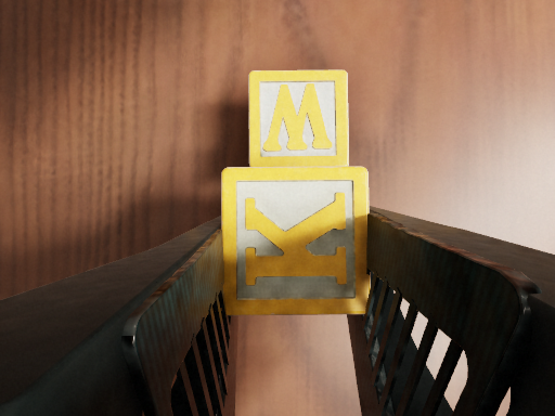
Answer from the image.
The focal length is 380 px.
**Question:** Where along the depth axis is the block located at (x=311, y=213), counting from the camera, in metres? Leave out the unit.
**Answer:** 0.076

**Question:** What distance separates point (x=343, y=216) from the block located at (x=311, y=213), in metres? Leave out the unit.
**Answer:** 0.006

**Question:** For point (x=271, y=250) and point (x=110, y=183), whose distance to the camera is larger?
**Answer:** point (x=110, y=183)

**Question:** the depth at point (x=343, y=216), in metres? Leave out the unit.
**Answer:** 0.075

**Question:** Looking at this photo, what's the depth of point (x=29, y=228), in metres? Leave out the unit.
**Answer:** 0.141

**Question:** distance from camera to point (x=492, y=68), in metres? Leave out the unit.
**Answer:** 0.144

**Question:** Depth to point (x=448, y=192), please. Report lengths in metres. Leave out the unit.
**Answer:** 0.142

